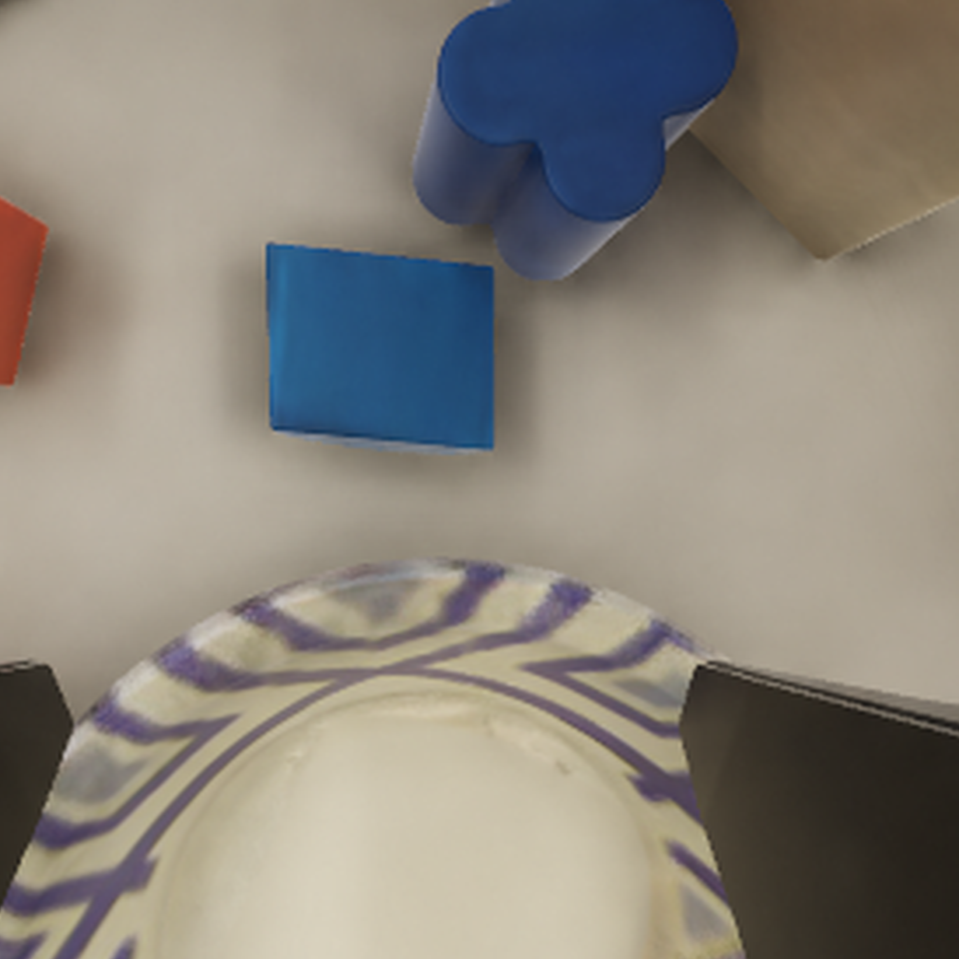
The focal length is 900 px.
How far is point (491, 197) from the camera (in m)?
0.150
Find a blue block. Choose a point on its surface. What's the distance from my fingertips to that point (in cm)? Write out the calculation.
Where the fingertips would meet: at (374, 690), depth ≈ 10.7 cm
Blue block: at (351, 341), depth ≈ 14.9 cm
Forward = object depth - fingertip depth = 14.9 - 10.7 = 4.2 cm
Right of the fingertips ≈ -0.7 cm
Down from the fingertips ≈ -5.3 cm
Distance = √(forward² + right² + down²) = √(4.2² + (-0.7)² + (-5.3)²) = 6.8 cm
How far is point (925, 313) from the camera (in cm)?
17.5
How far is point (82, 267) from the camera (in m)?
0.160
